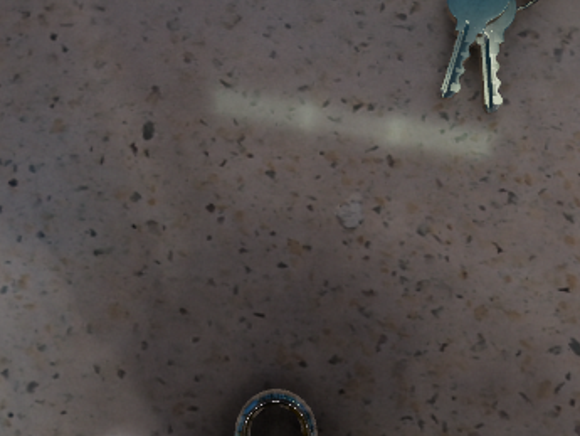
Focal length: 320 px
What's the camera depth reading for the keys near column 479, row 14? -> around 9.8 cm
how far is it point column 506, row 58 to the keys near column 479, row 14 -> around 1.5 cm
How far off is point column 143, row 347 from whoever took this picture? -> around 8.7 cm
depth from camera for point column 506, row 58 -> around 10.1 cm
